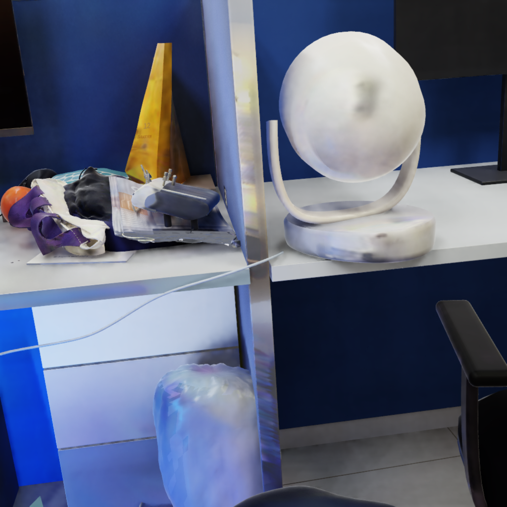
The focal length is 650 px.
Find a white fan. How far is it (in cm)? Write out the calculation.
Location: (347, 76)
Edges: (336, 32), (359, 262)
Apparent size = √((359 − 336)² + (262 − 32)²) = 231 px
True size ≈ 32.9 cm
Depth = focal length × true size / apparent size = 650 × 32.9 / 231 = 92.6 cm
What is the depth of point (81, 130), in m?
1.451
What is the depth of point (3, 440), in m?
1.585
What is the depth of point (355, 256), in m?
0.939
